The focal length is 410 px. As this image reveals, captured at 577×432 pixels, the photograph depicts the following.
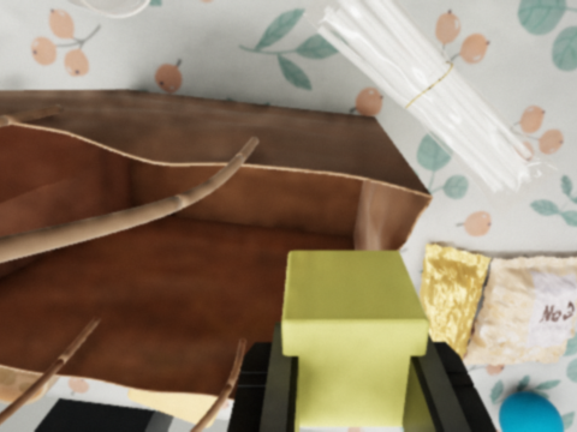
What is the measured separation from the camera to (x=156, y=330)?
21.6 centimetres

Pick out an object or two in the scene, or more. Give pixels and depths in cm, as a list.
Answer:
- small yellow cube (361,365): 9.5 cm
- white straws (416,87): 30.8 cm
- beige snack bag (552,286): 35.8 cm

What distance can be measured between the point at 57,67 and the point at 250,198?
193 millimetres

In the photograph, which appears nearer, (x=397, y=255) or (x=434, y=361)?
(x=434, y=361)

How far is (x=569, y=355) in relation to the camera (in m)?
0.413

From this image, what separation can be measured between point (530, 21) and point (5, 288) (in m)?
0.397

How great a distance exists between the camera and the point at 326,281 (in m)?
0.106

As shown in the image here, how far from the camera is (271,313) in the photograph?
0.804 feet

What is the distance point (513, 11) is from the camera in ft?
0.989

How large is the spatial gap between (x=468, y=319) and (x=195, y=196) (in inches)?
14.22

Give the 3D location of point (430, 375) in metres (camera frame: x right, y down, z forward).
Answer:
(0.031, 0.035, 0.088)

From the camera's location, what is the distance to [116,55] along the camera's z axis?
13.50 inches

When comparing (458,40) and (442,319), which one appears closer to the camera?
(458,40)

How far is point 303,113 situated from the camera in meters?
0.312

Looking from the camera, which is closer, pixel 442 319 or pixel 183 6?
pixel 183 6

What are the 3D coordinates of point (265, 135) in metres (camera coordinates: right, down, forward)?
(-0.011, -0.038, 0.194)

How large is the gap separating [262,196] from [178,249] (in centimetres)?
9.5

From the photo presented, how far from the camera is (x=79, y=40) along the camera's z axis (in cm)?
34.1
